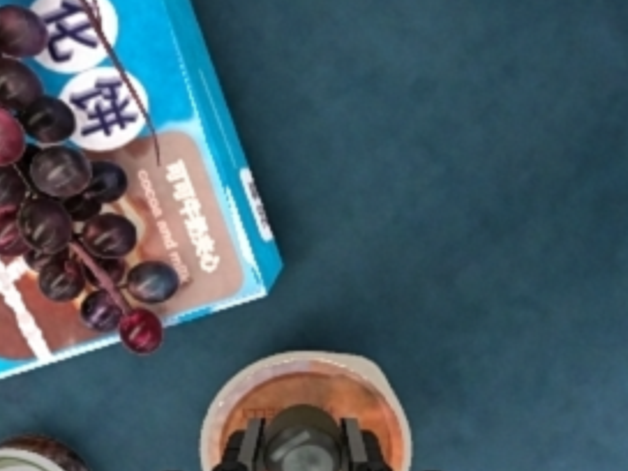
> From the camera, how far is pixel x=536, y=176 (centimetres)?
~26.1cm.
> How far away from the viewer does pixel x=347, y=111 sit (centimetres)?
~25.8cm.
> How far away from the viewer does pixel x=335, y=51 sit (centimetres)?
~25.6cm.
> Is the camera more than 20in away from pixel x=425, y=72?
Nope.
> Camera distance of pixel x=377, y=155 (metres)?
~0.259m.
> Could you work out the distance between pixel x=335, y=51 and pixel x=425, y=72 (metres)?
~0.043m.
